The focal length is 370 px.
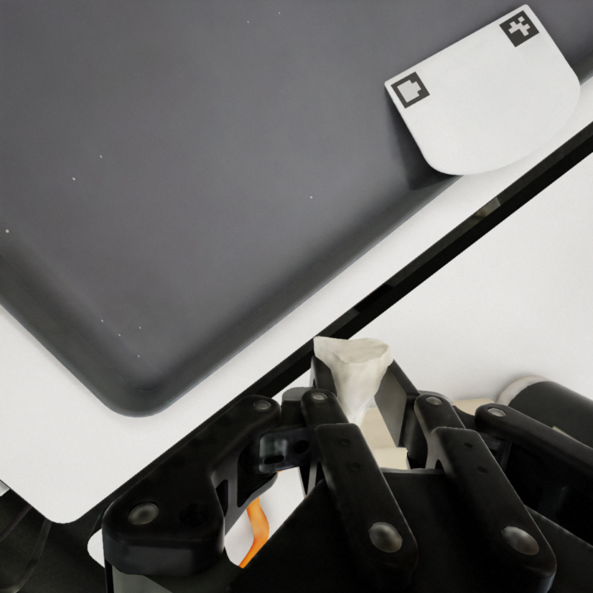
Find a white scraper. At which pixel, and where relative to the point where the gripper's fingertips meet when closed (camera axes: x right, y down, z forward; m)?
(524, 87), offset (0.133, -0.180, 0.085)

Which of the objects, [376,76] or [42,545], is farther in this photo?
[42,545]

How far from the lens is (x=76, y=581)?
1.053 meters

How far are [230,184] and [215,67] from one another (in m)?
0.073

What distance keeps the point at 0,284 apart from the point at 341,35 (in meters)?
0.273

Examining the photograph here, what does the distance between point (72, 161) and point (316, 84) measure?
6.62 inches

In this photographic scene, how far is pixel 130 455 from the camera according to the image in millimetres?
282

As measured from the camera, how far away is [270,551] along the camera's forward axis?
0.070 meters

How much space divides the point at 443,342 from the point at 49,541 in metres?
1.245

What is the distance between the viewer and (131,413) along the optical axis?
0.815 feet

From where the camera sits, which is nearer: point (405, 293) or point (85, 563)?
point (405, 293)

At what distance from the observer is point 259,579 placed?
64 mm

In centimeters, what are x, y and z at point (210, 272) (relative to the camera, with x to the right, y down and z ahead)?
(-6.1, -1.7, 26.3)

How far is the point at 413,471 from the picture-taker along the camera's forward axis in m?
0.095

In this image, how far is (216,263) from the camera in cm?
26.3

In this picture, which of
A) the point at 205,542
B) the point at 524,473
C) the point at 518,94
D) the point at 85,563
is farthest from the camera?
the point at 85,563

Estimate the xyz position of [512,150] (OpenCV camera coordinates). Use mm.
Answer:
(148, -100, 253)

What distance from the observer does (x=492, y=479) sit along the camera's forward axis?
8.2cm
